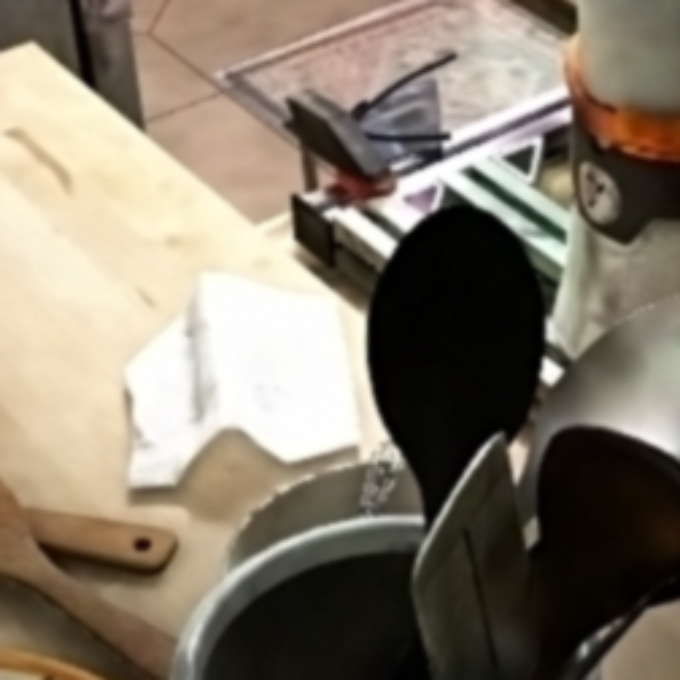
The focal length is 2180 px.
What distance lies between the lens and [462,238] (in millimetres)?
772

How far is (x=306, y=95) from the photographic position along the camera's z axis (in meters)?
1.364

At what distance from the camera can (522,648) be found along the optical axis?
2.319 ft

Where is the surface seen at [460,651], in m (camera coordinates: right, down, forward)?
(0.036, 0.092, 0.650)

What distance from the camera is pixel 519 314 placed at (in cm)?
77.3

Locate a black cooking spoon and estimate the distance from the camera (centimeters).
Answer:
(441,327), 77.7 centimeters

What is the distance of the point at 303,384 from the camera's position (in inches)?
44.54

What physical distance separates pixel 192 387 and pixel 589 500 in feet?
1.618

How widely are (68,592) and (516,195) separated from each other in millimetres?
448

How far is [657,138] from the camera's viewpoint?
1.057 metres

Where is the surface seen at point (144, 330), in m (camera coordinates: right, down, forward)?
(-0.106, -0.005, 1.194)

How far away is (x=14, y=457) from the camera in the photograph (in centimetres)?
111.4

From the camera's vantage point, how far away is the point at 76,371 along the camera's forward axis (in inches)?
46.03

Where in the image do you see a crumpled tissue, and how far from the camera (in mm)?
(228, 325), 1143 mm

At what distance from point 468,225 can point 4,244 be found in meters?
0.557

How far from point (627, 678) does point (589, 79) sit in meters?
0.305

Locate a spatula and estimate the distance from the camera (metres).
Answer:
(468,565), 0.638 metres
